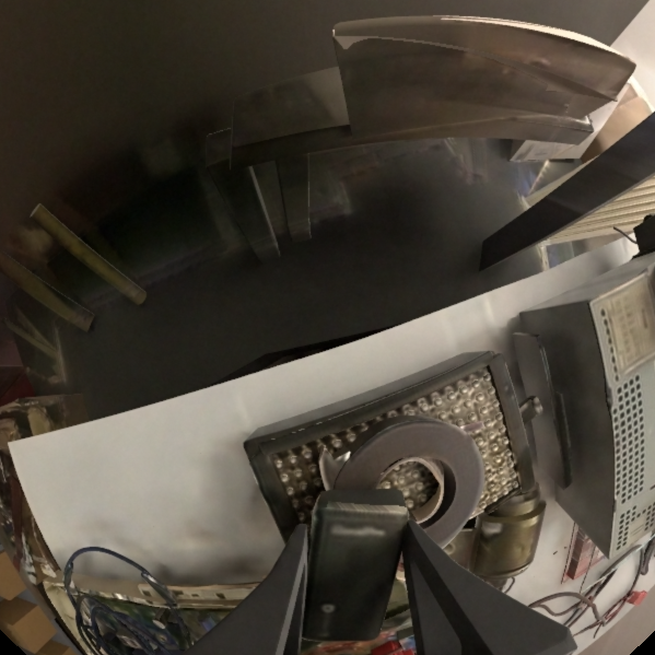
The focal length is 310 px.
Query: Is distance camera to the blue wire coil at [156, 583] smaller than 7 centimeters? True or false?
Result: false
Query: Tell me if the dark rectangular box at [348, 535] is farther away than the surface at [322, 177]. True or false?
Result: false
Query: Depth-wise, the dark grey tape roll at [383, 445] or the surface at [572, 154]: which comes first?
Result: The closer one is the dark grey tape roll at [383, 445].
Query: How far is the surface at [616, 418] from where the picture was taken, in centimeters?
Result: Roughly 11.1 centimeters from the viewpoint.
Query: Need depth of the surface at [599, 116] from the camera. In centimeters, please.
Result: Close to 45.1 centimeters.
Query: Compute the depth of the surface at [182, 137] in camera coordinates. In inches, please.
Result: About 16.9 inches from the camera.
